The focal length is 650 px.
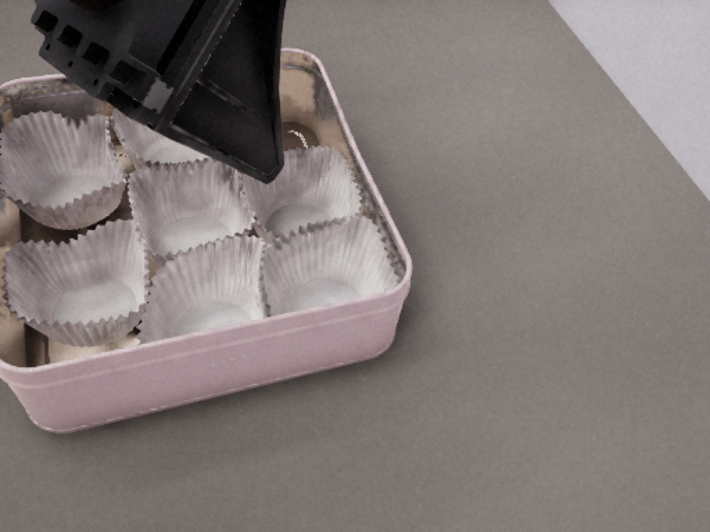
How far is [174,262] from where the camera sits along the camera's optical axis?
31.5 cm

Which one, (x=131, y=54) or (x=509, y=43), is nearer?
(x=131, y=54)

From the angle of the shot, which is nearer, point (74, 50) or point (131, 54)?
point (131, 54)

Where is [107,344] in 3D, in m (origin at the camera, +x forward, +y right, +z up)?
(0.319, -0.122, -0.039)

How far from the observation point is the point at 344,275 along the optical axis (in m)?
0.355

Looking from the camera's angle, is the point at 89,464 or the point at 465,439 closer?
the point at 89,464

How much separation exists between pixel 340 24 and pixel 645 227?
0.270 metres

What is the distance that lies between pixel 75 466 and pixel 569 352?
24.7 cm

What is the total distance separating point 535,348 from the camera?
34.4 cm

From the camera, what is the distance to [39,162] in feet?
1.208

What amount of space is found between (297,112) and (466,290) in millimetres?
162

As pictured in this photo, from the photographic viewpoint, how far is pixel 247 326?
26.9cm

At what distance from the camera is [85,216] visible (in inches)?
13.59

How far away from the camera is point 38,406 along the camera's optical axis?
0.890ft

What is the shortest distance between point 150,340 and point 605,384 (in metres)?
0.228

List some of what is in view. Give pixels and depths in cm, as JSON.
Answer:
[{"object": "white paper cup", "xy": [65, 272], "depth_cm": 32.9}]

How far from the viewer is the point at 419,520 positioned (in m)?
0.285

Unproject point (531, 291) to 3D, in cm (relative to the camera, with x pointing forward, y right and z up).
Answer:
(36.6, 10.0, -1.4)
